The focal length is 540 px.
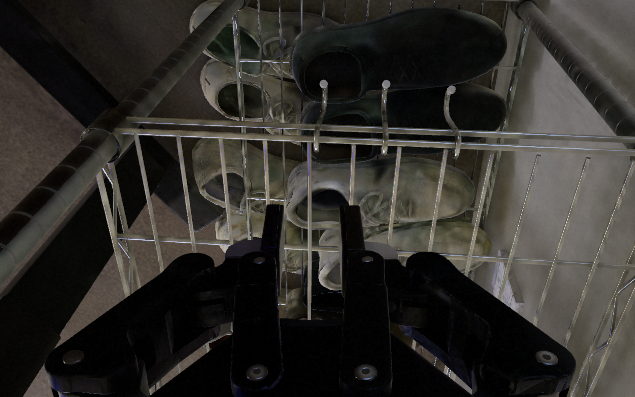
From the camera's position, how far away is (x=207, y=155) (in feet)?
3.194

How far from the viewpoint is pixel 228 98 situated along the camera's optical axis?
0.947 metres

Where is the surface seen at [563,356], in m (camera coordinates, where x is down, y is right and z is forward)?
(0.039, 0.061, 0.134)

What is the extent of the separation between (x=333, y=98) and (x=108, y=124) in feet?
1.315

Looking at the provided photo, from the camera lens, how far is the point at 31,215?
285 mm

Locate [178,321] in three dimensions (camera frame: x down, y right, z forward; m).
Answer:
(0.039, -0.045, 0.172)

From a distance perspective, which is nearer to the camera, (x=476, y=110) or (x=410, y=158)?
(x=476, y=110)

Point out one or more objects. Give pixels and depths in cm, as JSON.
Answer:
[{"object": "dark shoe", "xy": [388, 39], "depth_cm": 68.1}, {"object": "metal hook", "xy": [323, 83], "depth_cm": 38.7}, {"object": "wire shoe rack", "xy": [99, 139], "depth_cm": 35.8}]

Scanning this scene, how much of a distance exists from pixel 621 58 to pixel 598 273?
20.4cm

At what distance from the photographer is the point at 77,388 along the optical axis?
129mm

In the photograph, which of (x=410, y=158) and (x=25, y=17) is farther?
(x=25, y=17)

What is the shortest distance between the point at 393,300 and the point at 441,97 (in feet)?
1.977

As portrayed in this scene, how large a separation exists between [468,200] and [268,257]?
684 mm

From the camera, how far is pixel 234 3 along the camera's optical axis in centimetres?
68.7

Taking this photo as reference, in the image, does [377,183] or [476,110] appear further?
[377,183]

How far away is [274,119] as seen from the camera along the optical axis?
90.2 cm

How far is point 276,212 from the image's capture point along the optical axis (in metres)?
0.209

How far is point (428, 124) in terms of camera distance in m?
0.727
